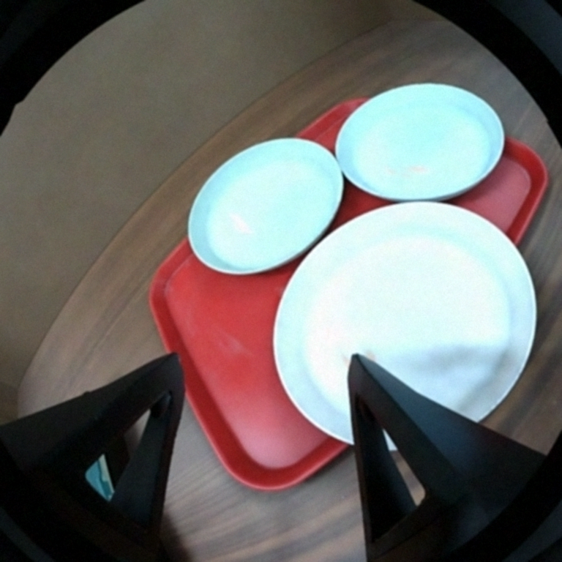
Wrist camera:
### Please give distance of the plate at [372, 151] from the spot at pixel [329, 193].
roughly 0.073m

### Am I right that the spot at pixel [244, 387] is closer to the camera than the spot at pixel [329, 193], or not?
yes

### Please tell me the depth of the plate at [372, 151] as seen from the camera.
roughly 0.282m

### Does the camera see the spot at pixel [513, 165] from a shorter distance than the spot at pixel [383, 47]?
yes

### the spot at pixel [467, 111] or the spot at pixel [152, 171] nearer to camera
the spot at pixel [467, 111]

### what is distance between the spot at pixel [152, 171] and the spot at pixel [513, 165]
roughly 0.599m

